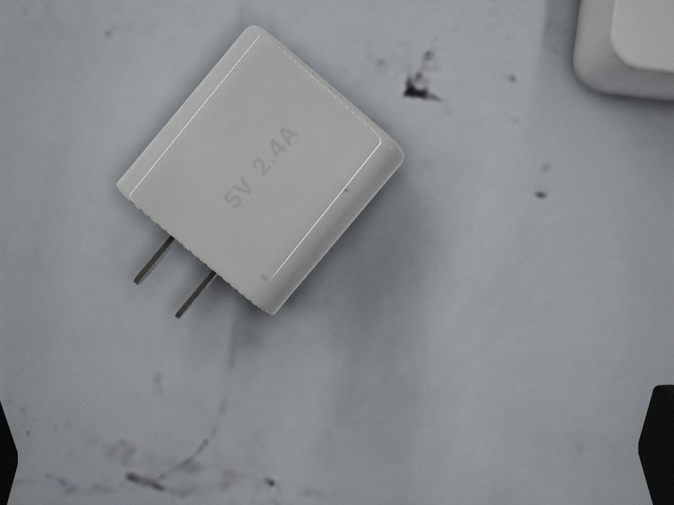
**what is distance between the white usb wall charger seen at [237, 196] and the spot at pixel [285, 217]
Report lengths in cm. Use a full sentence.**
The white usb wall charger seen at [237, 196] and the spot at pixel [285, 217] are 1.2 centimetres apart.

**How much distance separates the camera from the white usb wall charger seen at [237, 196]? Report lengths in cm. Use a full sentence.**
The distance from the camera to the white usb wall charger seen at [237, 196] is 16.0 centimetres.

**how far away is the spot at pixel [233, 14] from the camera in this shot
Report lengths in cm. Use a full sentence.**
The estimated depth of the spot at pixel [233, 14] from the camera is 18.8 centimetres.

**What is the depth value of the spot at pixel [314, 329]? Report lengths in cm. Use a full sentence.**
In this image, the depth of the spot at pixel [314, 329] is roughly 19.0 centimetres.

**Distance from the spot at pixel [297, 190] to the spot at pixel [366, 50]? Report lengths in cm. Use a full sentence.**
Going straight from the spot at pixel [366, 50] to the spot at pixel [297, 190] covers 5.1 centimetres.

**distance the spot at pixel [414, 180] and the spot at pixel [601, 68]
Report lengths in cm. Use a full sentence.**
The distance of the spot at pixel [414, 180] from the spot at pixel [601, 68] is about 5.3 centimetres.

**Estimate depth: the spot at pixel [414, 180]. Report lengths in cm. Use a full sentence.**
As far as I can tell, the spot at pixel [414, 180] is 18.9 centimetres from the camera.

